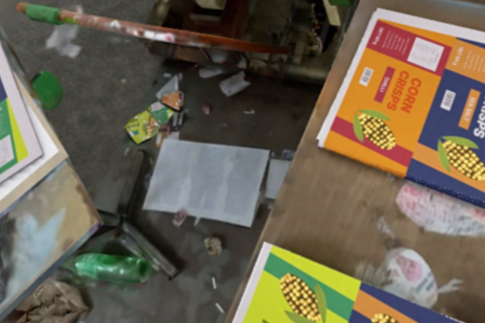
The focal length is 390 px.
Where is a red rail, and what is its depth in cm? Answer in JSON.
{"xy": [71, 19], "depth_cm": 90.4}
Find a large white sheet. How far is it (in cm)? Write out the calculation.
Position in the image: (224, 180)
Edge pixels: (200, 218), (213, 143)
Size in the image = sqrt((213 - 200)^2 + (218 - 143)^2) = 76 px
Physical size: about 30.2 cm
Depth = focal length * physical size / size in the image = 390 * 30.2 / 76 = 155.0 cm
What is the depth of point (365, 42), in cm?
77.1
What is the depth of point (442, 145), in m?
0.671
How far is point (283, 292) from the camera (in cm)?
62.2
